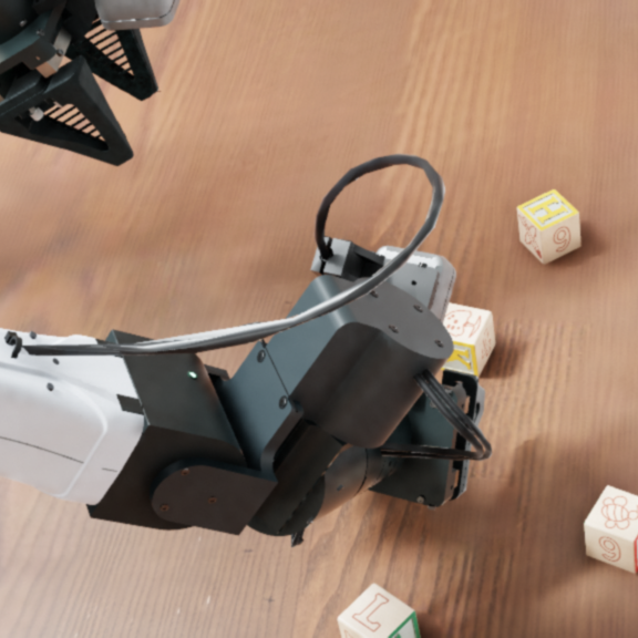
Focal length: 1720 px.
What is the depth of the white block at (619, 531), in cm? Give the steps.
Physical size ≈ 4.0 cm
Edge pixels: (607, 563), (633, 495)
Size in the image = √((633 - 607)² + (563 - 495)²) = 73 px
Depth = focal length · physical size / size in the image = 1720 · 4.0 / 73 = 94.2 cm
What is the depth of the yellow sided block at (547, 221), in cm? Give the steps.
Physical size ≈ 4.1 cm
Edge pixels: (536, 197), (563, 254)
Size in the image = √((563 - 536)² + (254 - 197)²) = 63 px
Depth = focal length · physical size / size in the image = 1720 · 4.1 / 63 = 111.9 cm
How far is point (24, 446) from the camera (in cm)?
73.3
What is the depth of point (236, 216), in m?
1.188
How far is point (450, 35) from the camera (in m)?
1.303
